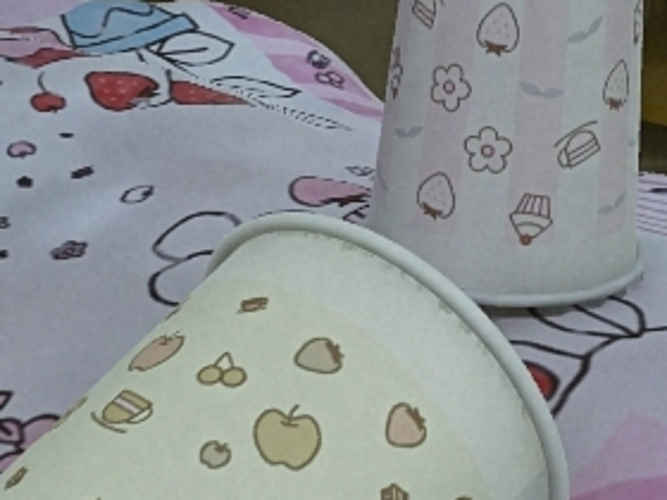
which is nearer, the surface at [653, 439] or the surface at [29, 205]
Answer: The surface at [653, 439] is in front.
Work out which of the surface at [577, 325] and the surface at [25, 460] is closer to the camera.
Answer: The surface at [25, 460] sits closer.
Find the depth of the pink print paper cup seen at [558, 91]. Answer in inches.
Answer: Looks like 9.8 inches.
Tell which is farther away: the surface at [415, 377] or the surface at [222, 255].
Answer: The surface at [222, 255] is further.
